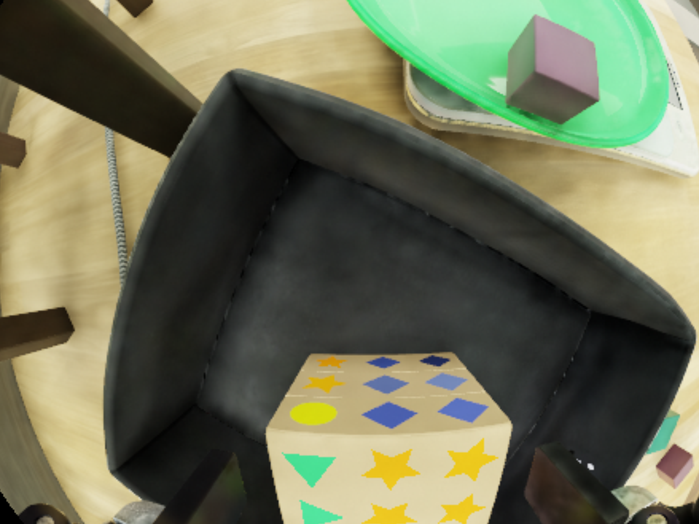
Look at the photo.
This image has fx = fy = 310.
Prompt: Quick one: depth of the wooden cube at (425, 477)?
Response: 57 mm.

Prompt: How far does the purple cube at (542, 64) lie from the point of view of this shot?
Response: About 62 mm from the camera.

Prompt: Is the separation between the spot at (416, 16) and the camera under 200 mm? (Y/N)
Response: Y

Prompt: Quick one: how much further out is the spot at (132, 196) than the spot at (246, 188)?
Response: Approximately 41 mm.

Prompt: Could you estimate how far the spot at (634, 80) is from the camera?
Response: 82 mm.

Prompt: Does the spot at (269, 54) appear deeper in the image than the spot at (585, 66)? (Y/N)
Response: Y

